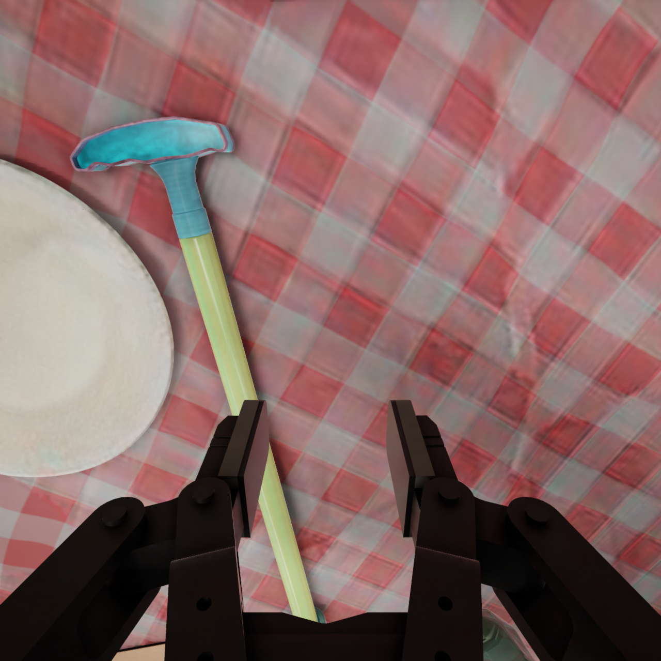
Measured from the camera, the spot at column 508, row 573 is 9.8 cm away.
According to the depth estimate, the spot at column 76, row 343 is 26.9 cm from the camera.
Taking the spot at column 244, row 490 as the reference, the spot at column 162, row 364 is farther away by 14.5 cm.
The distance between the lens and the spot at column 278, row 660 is 7.1 cm.
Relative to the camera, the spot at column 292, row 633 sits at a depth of 7.5 cm.
